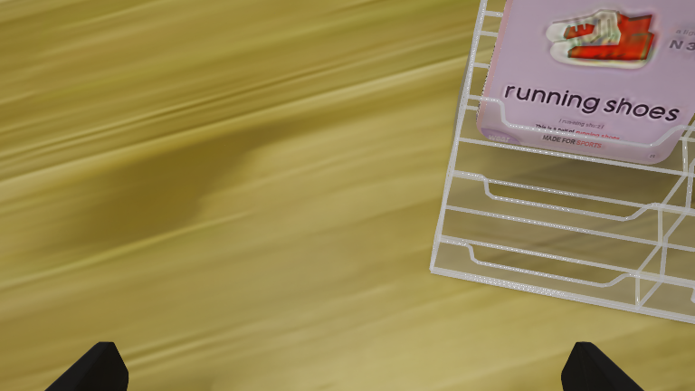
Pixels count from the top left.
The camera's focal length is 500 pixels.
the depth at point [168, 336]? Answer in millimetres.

approximately 247 millimetres

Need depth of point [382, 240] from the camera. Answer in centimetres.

approximately 25.8 centimetres

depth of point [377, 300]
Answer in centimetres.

approximately 24.7 centimetres

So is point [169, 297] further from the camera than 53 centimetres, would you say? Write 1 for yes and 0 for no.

0

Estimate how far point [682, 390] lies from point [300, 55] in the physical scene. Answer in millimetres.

approximately 259 millimetres

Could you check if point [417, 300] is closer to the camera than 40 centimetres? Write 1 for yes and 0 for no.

1

